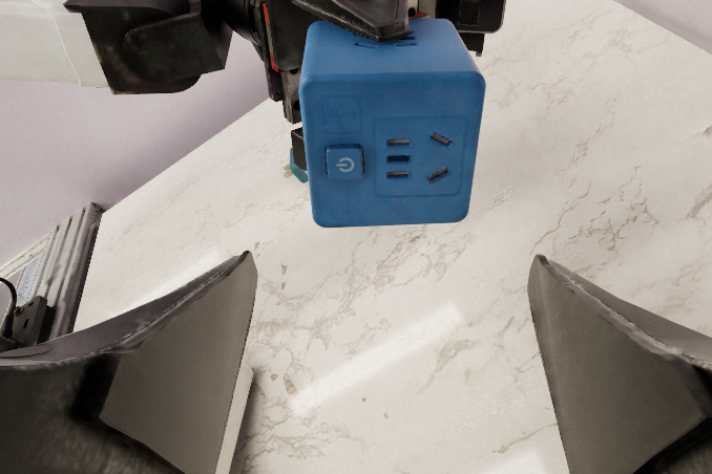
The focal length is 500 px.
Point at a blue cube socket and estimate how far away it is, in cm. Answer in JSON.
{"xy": [403, 172], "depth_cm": 17.9}
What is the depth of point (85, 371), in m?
0.076
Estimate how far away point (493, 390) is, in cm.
31.1
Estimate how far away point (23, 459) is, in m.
0.064
